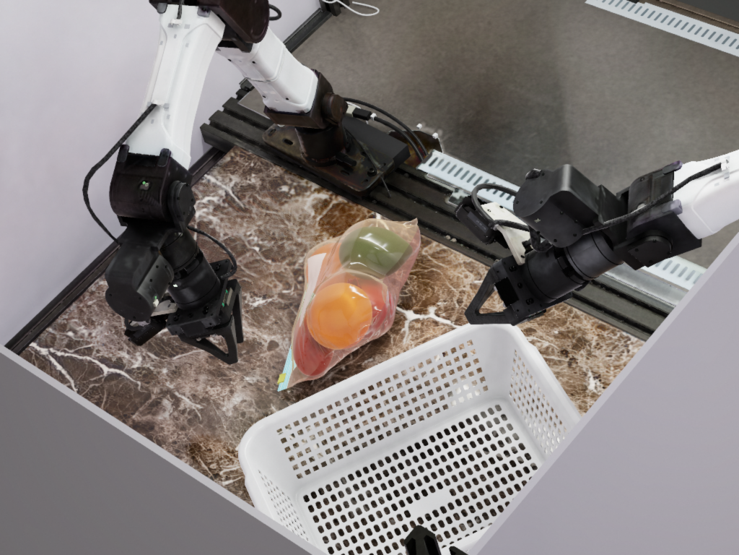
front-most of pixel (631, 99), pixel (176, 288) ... Pixel (176, 288)
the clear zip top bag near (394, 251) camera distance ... 2.0 m
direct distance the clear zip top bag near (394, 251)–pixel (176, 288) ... 0.3 m
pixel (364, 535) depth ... 1.9 m
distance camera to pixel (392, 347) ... 2.0 m
